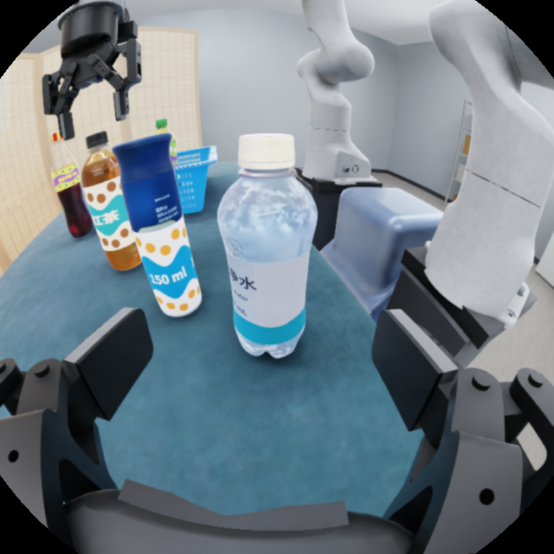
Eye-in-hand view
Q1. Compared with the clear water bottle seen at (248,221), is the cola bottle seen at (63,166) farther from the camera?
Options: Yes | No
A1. Yes

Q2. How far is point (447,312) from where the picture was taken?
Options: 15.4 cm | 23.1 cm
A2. 23.1 cm

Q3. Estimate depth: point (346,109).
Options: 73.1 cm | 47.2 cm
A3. 47.2 cm

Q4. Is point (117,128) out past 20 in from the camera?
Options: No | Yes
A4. Yes

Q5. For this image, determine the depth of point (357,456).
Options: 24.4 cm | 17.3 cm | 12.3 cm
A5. 12.3 cm

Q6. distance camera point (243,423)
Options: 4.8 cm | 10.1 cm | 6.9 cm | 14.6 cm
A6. 14.6 cm

